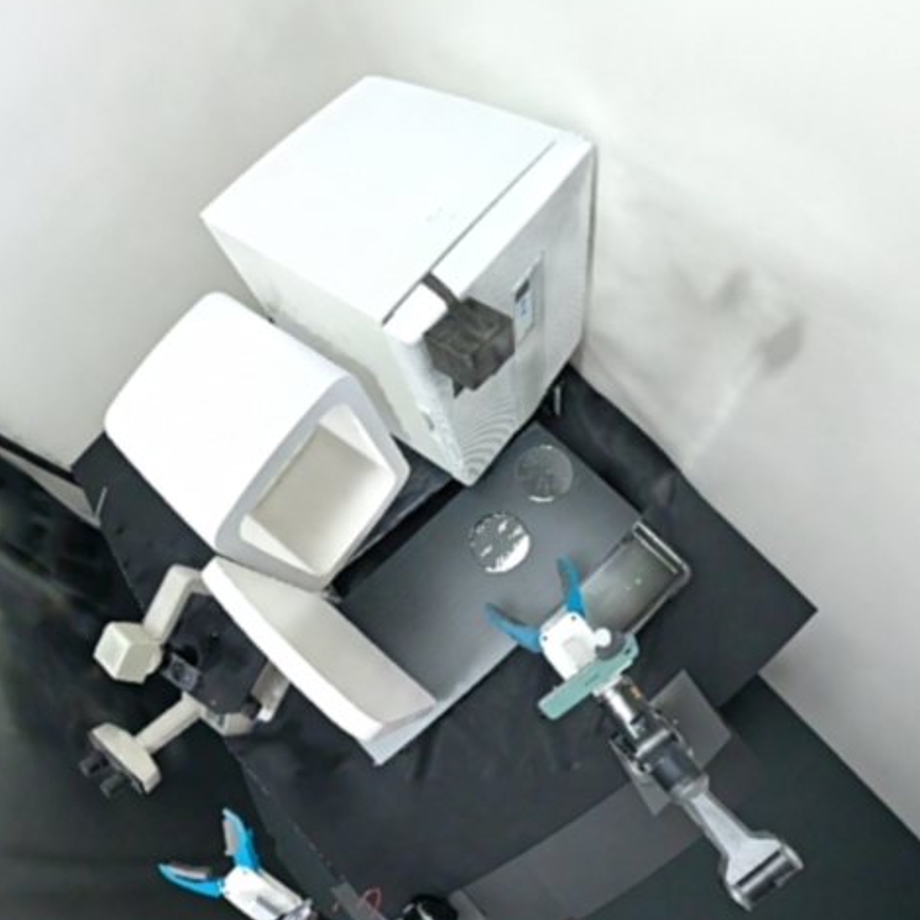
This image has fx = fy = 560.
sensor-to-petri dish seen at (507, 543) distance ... 0.890 m.
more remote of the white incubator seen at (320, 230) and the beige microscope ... The beige microscope.
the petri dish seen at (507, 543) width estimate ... 0.097 m.
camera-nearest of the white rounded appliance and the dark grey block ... The dark grey block.
